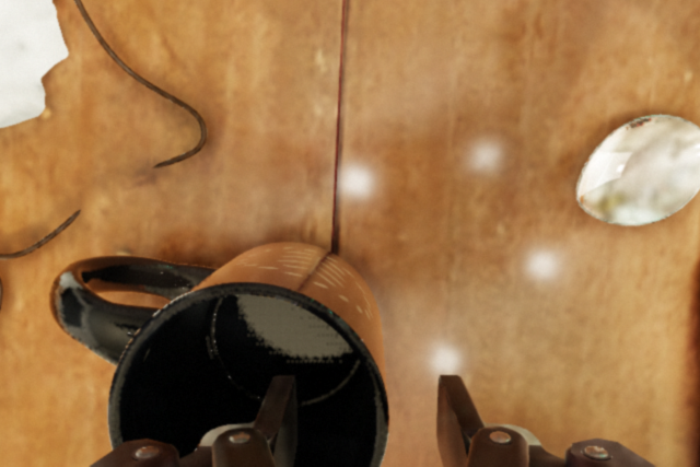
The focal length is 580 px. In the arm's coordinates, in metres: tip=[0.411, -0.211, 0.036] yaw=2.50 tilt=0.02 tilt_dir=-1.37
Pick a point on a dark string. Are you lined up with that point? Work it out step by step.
Dark string: at (0, 292)
Where the gripper would land: (367, 325)
Offset right in the picture: about -0.166 m
Offset up in the picture: about 0.013 m
Picture right, in the arm's axes = (cos(yaw), sin(yaw)) = (cos(2.50), sin(2.50)) = (-0.801, 0.598)
Picture up, in the arm's axes = (-sin(yaw), cos(yaw)) = (-0.598, -0.801)
Move = offset right * picture right + offset up * picture up = -0.166 * (-0.801, 0.598) + 0.013 * (-0.598, -0.801) = (0.125, -0.110) m
New position = tip + move = (0.411, -0.211) + (0.125, -0.110) = (0.536, -0.321) m
Length of the move = sqrt(0.125^2 + (-0.110)^2) = 0.167 m
Lined up (within 0.02 m)? 0.167 >= 0.02, so no
